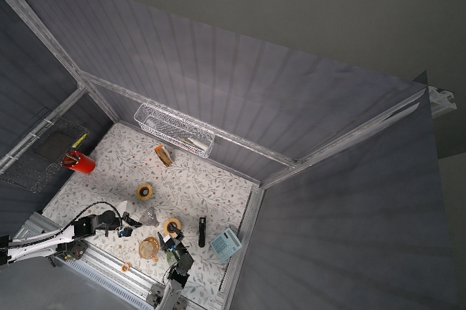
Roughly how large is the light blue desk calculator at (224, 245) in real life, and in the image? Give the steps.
Real span ≈ 14.8 cm
Edge pixels: (215, 253), (236, 236)
Apparent span = √((236 - 215)² + (253 - 236)²) = 27 px
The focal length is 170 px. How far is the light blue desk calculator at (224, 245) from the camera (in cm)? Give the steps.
Depth = focal length · real span / apparent span = 170 · 14.8 / 27 = 93.2 cm
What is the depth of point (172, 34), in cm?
43.8
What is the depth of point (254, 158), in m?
0.911
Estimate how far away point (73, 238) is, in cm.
69.3
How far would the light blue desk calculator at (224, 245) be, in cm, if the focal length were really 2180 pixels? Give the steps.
Depth = focal length · real span / apparent span = 2180 · 14.8 / 27 = 1195.0 cm
